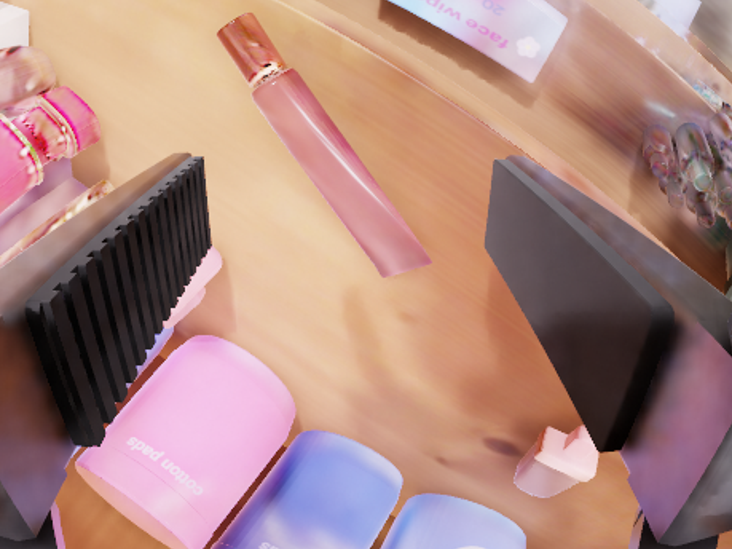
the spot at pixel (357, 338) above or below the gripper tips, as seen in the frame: Below.
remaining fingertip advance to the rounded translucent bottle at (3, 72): 12.3 centimeters.
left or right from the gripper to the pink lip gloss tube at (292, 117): Left.
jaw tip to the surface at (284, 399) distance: 23.6 centimeters.
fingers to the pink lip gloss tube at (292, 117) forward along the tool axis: 7.0 centimeters.
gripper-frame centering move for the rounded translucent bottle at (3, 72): Left 17.7 centimeters, up 3.6 centimeters.
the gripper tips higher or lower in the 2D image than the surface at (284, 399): Higher.
